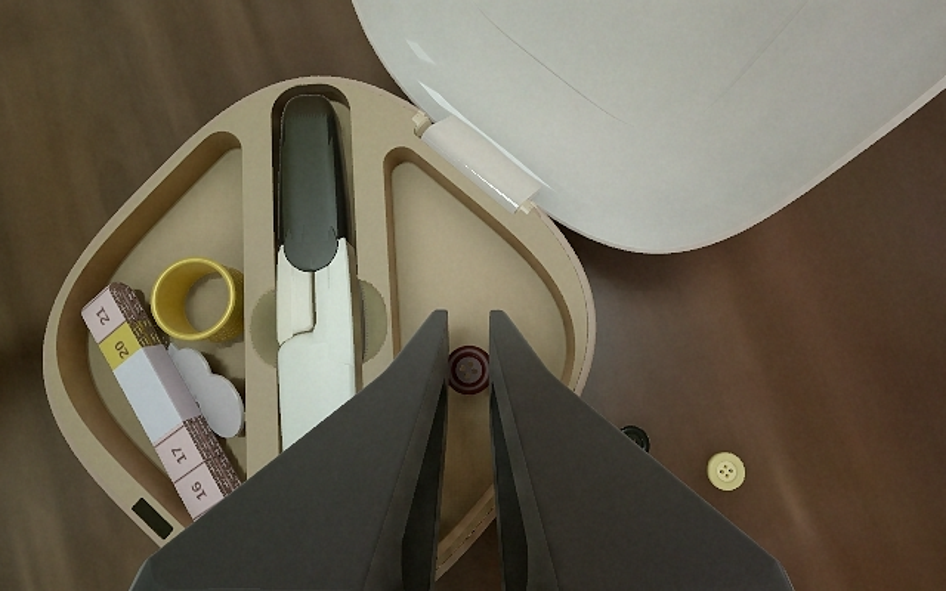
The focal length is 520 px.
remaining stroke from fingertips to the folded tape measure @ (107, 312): 1.0 cm
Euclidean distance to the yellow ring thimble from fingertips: 7.4 cm
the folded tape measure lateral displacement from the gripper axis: left: 8.7 cm
